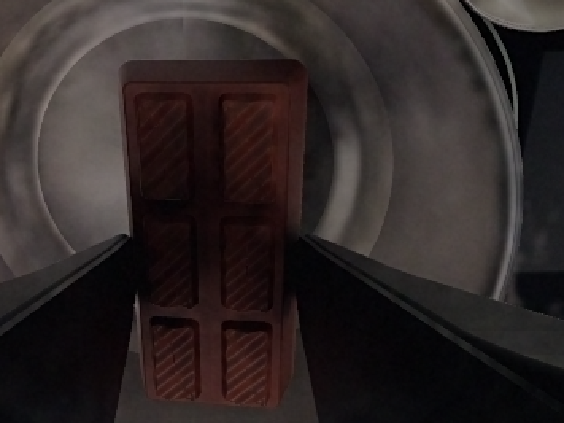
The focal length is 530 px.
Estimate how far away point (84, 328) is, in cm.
6.7
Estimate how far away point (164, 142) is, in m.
0.088
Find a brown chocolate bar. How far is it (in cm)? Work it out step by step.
Position in the image: (194, 274)
Edges: (212, 59), (212, 403)
Apparent size = 403 - 59 = 344 px
Actual size ~ 6.8 cm
Depth = focal length * actual size / apparent size = 530 * 6.8 / 344 = 10.5 cm
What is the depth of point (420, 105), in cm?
10.5
